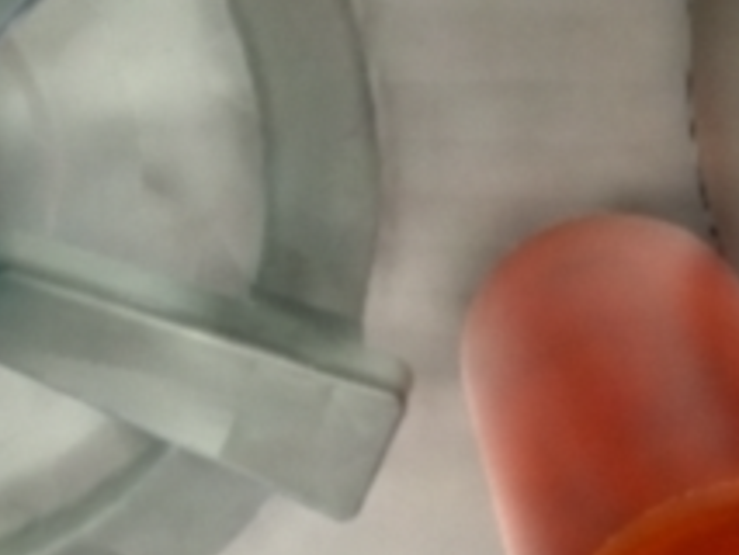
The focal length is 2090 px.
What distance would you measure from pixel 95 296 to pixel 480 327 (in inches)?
1.77

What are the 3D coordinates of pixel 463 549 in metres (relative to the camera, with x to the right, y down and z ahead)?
(0.012, 0.034, 0.262)

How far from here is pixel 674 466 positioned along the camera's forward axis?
0.572 ft

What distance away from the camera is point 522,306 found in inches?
8.96

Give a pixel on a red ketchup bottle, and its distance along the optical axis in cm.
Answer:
[647, 515], 16.9 cm

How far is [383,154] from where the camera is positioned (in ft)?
0.797

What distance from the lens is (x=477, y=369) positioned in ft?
0.765

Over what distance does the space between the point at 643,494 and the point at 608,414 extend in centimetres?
1.8

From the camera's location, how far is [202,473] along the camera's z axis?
0.800ft

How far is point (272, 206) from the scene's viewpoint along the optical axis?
23.2cm

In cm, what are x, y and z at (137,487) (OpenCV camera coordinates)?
(-2.7, 2.5, 24.5)

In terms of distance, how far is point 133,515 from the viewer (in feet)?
0.806

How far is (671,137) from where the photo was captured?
0.243m
